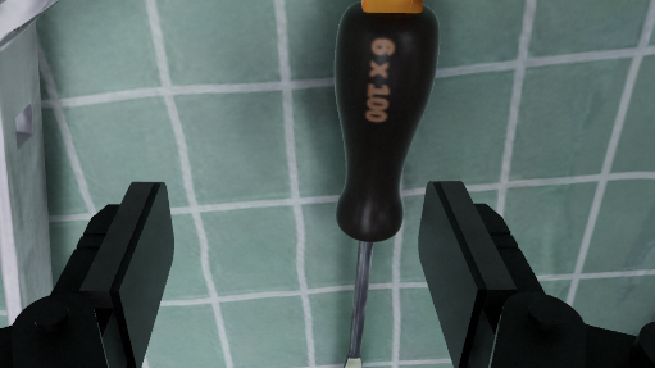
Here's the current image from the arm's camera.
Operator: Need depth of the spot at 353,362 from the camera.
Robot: 24.5 centimeters from the camera.
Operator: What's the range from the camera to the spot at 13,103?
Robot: Close to 15.8 centimeters.
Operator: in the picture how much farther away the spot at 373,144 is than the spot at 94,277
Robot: 7.7 centimeters more distance.
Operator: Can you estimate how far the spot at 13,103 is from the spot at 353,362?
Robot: Close to 17.1 centimeters.
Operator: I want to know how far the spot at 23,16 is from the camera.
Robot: The camera is 11.0 centimeters from the spot at 23,16.
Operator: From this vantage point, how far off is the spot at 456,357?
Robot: The depth is 10.4 centimeters.
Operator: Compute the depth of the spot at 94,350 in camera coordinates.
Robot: About 7.7 centimeters.
